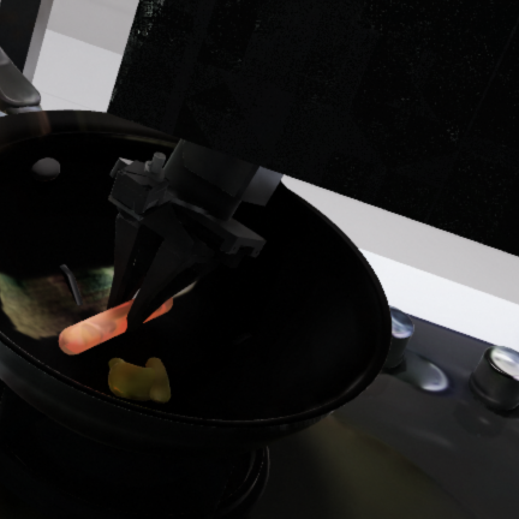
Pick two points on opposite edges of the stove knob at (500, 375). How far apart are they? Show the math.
Real span ≈ 5.2 cm
Opposite edges: (486, 404), (514, 349)
Apparent span = √((514 − 486)² + (404 − 349)²) = 62 px
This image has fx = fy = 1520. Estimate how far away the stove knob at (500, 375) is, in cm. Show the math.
Distance from the camera = focal length × real span ÷ apparent span = 1520 × 5.2 ÷ 62 = 127.5 cm
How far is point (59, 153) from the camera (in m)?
1.119
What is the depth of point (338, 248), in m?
1.095
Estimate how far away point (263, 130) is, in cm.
70.4
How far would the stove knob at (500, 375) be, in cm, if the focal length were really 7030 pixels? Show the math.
Distance from the camera = focal length × real span ÷ apparent span = 7030 × 5.2 ÷ 62 = 589.6 cm
